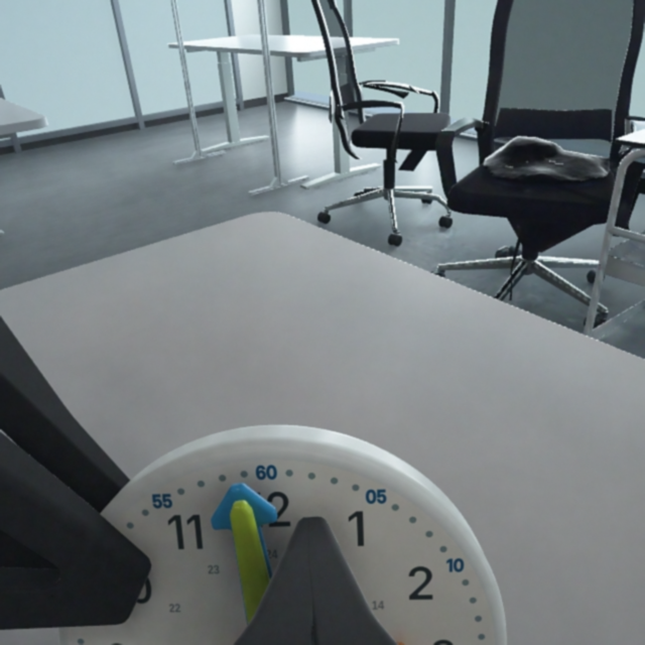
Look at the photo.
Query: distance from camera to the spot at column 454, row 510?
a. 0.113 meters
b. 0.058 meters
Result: a
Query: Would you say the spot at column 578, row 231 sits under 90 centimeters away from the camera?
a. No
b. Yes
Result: a
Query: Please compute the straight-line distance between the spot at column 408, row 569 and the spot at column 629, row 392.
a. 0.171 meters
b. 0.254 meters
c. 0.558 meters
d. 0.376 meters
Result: d
